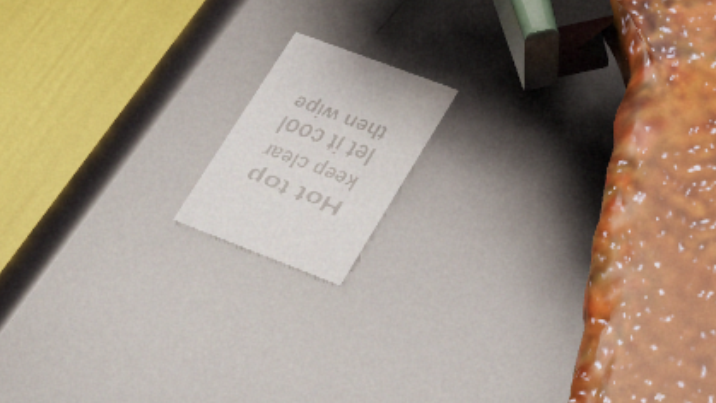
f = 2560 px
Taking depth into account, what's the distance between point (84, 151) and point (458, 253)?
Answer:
Estimated: 27.4 cm.
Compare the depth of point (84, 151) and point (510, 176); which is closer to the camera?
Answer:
Point (510, 176) sits closer.
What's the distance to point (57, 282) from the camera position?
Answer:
Around 38.1 cm.
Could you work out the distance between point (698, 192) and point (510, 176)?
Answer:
Around 5.1 cm, point to point.
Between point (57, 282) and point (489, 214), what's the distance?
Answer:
Somewhere around 6.5 cm.
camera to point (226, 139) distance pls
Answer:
Looks like 39.0 cm.
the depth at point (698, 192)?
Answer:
About 33.4 cm from the camera.
